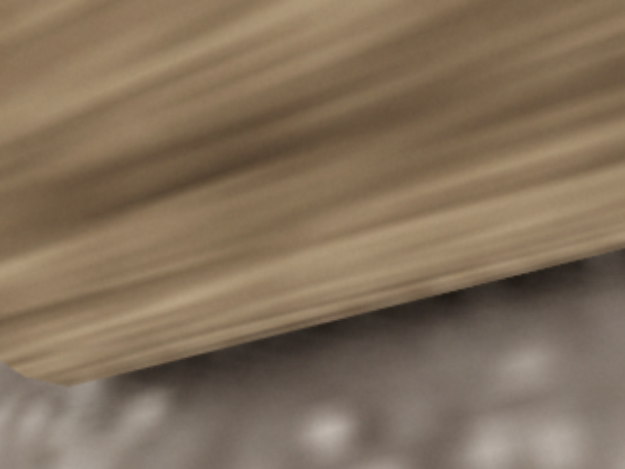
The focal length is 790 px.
Q: Estimate the true distance between the surface at 620,47 and the surface at 329,333.
A) 4.0 cm
B) 6.0 cm
A: A
Q: Is the surface at 620,47 at less than 10 cm from the camera?
A) Yes
B) No
A: A
Q: What is the true 3D distance from the surface at 174,32 to the surface at 155,213? Measure in cm.
A: 1.6 cm
